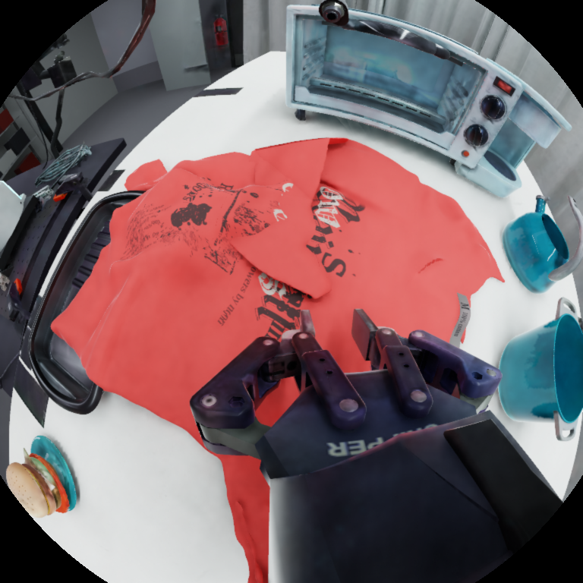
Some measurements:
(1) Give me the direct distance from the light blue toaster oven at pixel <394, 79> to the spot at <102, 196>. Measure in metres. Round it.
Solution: 0.45
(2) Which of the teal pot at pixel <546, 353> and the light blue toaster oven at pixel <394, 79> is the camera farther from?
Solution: light blue toaster oven
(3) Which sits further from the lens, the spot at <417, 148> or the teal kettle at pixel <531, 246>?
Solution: spot at <417, 148>
